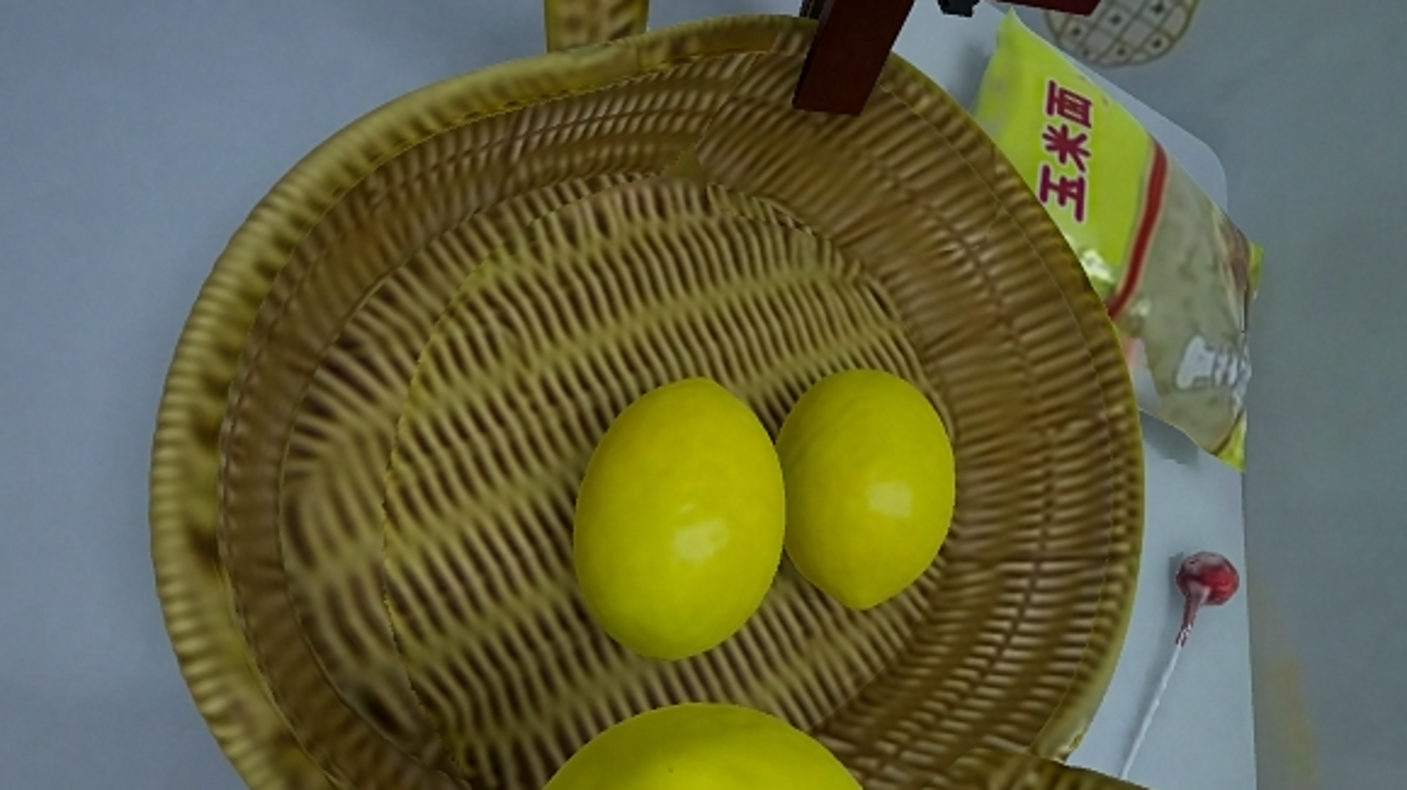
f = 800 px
Judging from the image, how far is the yellow lemon at <667, 455> from the red lollipop at <1208, 574>? Reply in plain English.
Answer: Just about 27.9 centimetres.
What's the actual width across the yellow lemon at <667, 455>? Reply in plain English.
Answer: Best guess: 5.6 centimetres.
When you look at this photo, can you tell me which of the two, the red lollipop at <1208, 574> or the yellow lemon at <667, 455>, is positioned farther away from the camera that took it? Reply in plain English.
Answer: My answer is the red lollipop.
